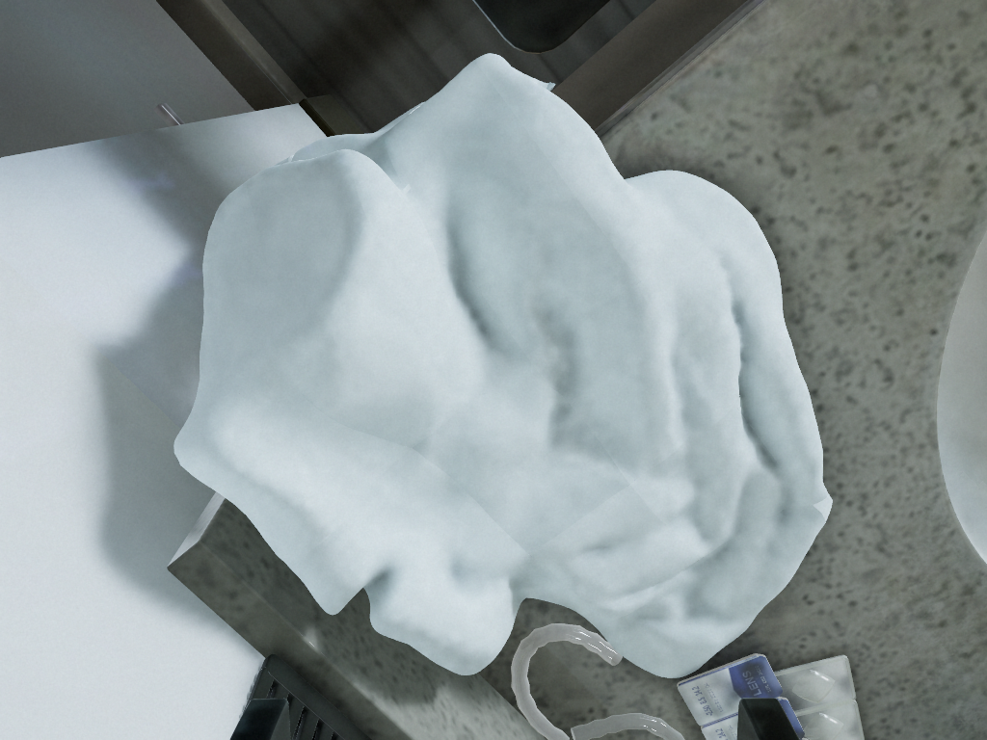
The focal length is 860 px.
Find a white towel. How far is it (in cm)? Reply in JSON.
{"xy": [438, 339], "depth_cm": 29.4}
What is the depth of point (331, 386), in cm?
27.5
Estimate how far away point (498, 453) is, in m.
0.329
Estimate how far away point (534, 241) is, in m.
0.309
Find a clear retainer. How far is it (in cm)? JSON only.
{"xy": [593, 727], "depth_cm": 43.8}
